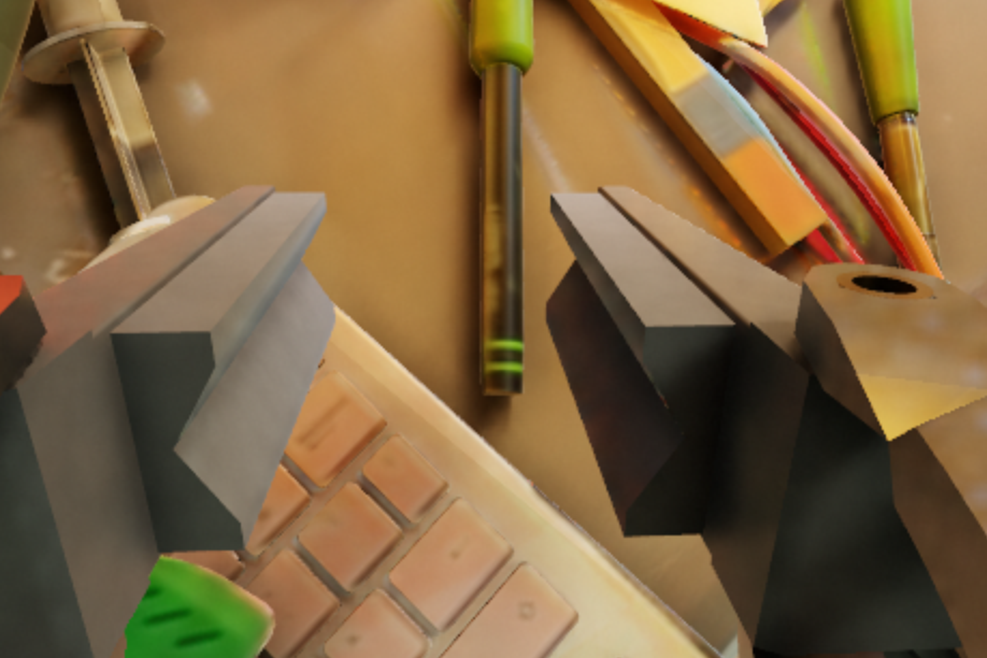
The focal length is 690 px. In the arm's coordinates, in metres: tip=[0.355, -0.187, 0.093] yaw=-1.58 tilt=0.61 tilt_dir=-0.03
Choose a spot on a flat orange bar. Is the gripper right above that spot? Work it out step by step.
Flat orange bar: at (710, 127)
Going straight down, the gripper lands at: (440, 321)
Gap right in the image ~ 0.061 m
Gap up in the image ~ 0.043 m
Image right, in the arm's axes = (cos(yaw), sin(yaw)) = (cos(-1.58), sin(-1.58)) = (-0.009, -1.000)
Image up, in the arm's axes = (-sin(yaw), cos(yaw)) = (1.000, -0.009)
Move = gap right * image right + gap up * image up = 0.061 * (-0.009, -1.000) + 0.043 * (1.000, -0.009) = (0.042, -0.061) m
New position = tip + move = (0.355, -0.187) + (0.042, -0.061) = (0.397, -0.248) m
Distance to move = sqrt(0.042**2 + (-0.061)**2) = 0.074 m
Lined up (within 0.02 m)? 0.074 >= 0.02, so no
